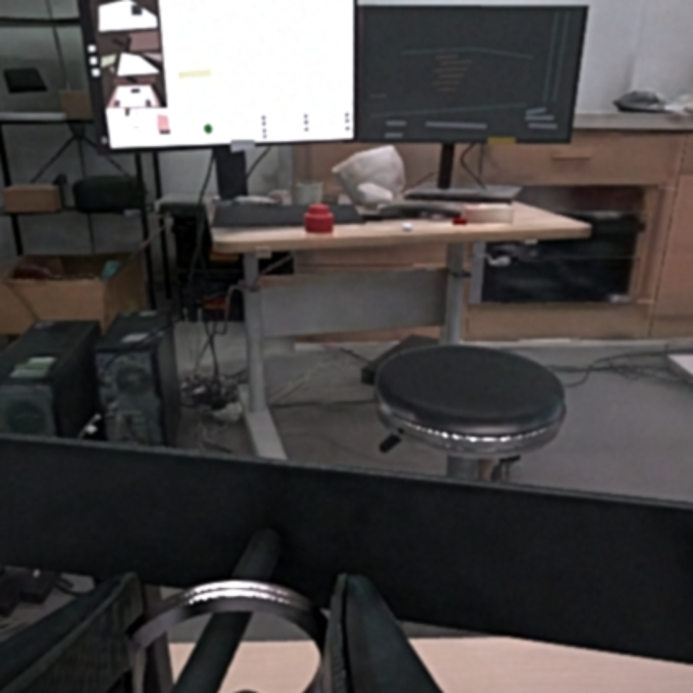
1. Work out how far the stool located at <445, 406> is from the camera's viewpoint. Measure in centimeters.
97.6 centimetres
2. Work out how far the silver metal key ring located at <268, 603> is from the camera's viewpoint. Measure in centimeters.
7.7 centimetres
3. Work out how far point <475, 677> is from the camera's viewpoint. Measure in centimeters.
32.3 centimetres
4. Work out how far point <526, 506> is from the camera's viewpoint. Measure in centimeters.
9.3 centimetres
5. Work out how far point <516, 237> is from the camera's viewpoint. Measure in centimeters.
139.2 centimetres
